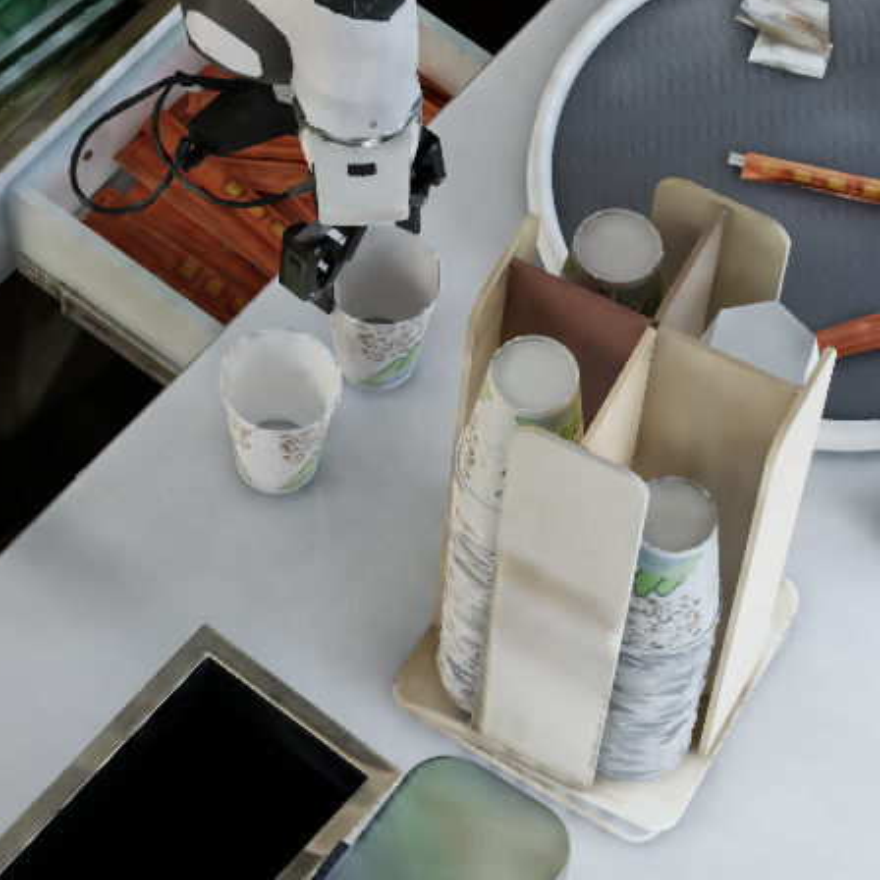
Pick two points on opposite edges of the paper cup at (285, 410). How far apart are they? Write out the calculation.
Physical span ≈ 7.7 cm
Edges: (226, 410), (333, 410)
Span in the image = 333 − 226 = 107 px
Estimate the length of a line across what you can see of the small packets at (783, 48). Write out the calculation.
Physical span ≈ 5.8 cm
Edges: (756, 38), (826, 65)
Span in the image = √((826 − 756)² + (65 − 38)²) = 75 px
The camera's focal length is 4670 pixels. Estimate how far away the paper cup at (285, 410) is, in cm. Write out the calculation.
Depth = focal length × physical span / span in the image = 4670 × 7.7 / 107 = 336.1 cm
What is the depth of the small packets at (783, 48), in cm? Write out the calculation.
Depth = focal length × physical span / span in the image = 4670 × 5.8 / 75 = 361.1 cm
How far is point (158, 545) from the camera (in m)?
3.44
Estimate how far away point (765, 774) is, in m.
3.35
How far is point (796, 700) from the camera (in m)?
3.38
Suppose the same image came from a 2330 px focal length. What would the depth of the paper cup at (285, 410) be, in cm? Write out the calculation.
Depth = focal length × physical span / span in the image = 2330 × 7.7 / 107 = 167.7 cm
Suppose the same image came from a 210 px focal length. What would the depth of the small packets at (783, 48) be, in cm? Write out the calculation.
Depth = focal length × physical span / span in the image = 210 × 5.8 / 75 = 16.2 cm
